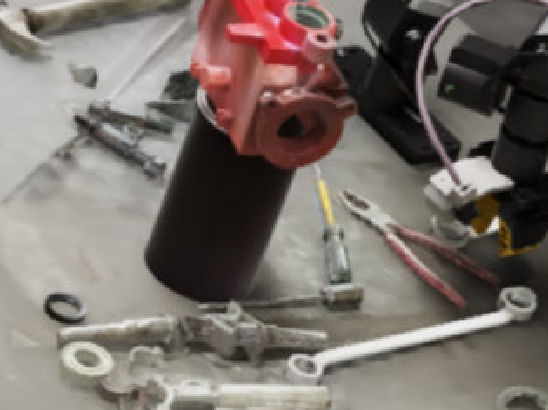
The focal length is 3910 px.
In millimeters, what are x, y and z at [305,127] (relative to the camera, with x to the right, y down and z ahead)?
(31, -77, 3901)

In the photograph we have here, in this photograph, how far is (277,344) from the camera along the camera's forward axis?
12.856 feet

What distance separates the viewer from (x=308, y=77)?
12.475ft

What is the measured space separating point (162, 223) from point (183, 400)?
0.771 ft

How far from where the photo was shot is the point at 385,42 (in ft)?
13.974

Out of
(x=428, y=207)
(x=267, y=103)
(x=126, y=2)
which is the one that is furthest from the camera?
(x=126, y=2)

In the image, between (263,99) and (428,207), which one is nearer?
(263,99)

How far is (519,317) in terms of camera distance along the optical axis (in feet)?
13.474

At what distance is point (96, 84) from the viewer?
4240 millimetres

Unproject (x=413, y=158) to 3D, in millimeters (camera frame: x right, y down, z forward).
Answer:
(153, -51, 4285)

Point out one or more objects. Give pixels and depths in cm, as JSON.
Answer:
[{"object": "metal shaft", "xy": [233, 332], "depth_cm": 388.8}, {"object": "red pump block", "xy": [275, 16], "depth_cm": 382.0}, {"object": "thin screwdriver", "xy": [347, 292], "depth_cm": 402.6}]

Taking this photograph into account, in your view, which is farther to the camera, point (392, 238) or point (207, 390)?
point (392, 238)

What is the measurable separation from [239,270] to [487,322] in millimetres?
290

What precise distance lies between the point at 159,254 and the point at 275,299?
13.0 centimetres

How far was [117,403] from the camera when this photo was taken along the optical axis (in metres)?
3.788

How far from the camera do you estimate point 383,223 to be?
417.0cm

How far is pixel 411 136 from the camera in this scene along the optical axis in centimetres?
430.4

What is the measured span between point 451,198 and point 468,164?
0.176 feet
